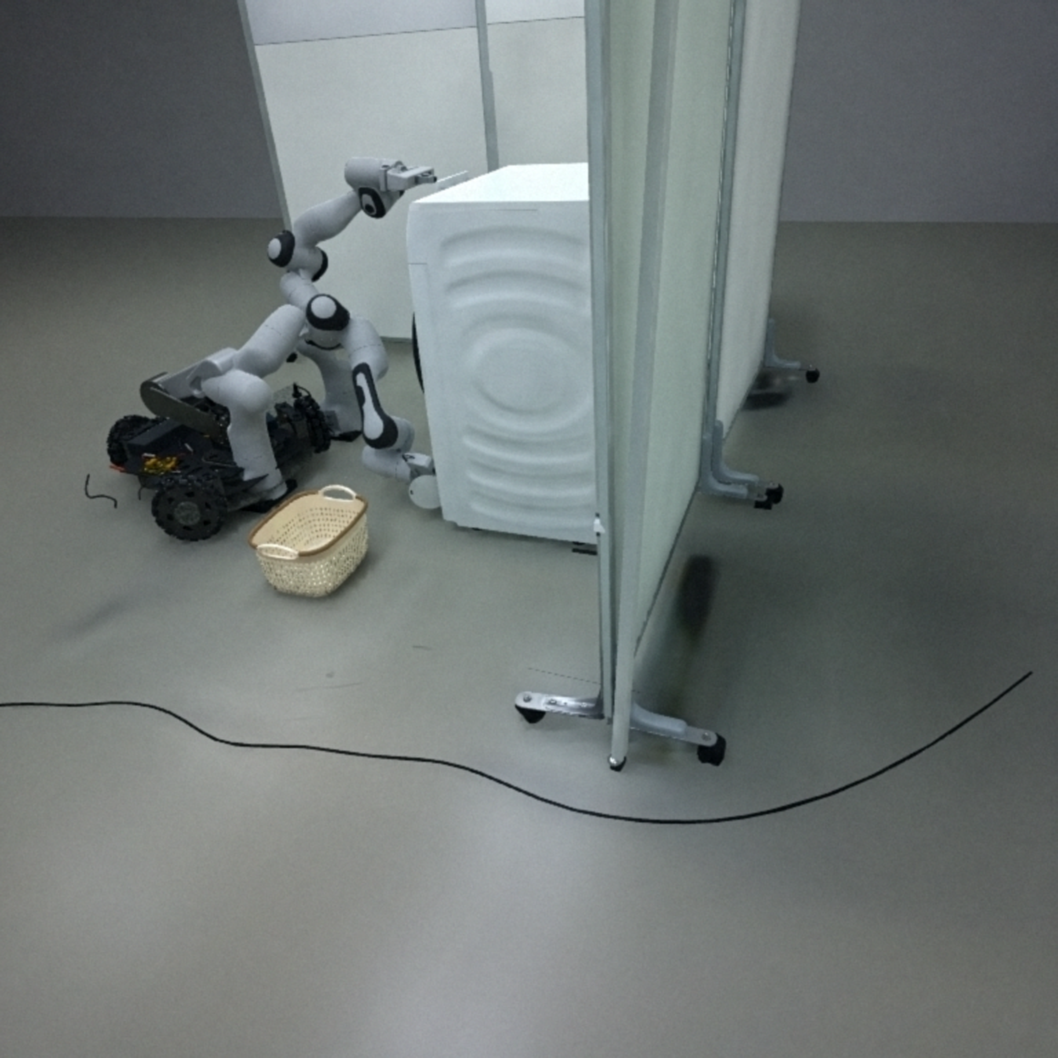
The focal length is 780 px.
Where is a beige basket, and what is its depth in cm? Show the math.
Position in the image: (294, 571)
Edge pixels: (270, 583), (359, 494)
Span in pixels = √((359 - 270)² + (583 - 494)²) = 126 px
Physical span ≈ 32.4 cm
Distance = focal length × physical span / span in pixels = 780 × 32.4 / 126 = 200.6 cm
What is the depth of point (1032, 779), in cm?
135.8
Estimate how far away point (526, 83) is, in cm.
264.9
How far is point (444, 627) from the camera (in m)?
1.811
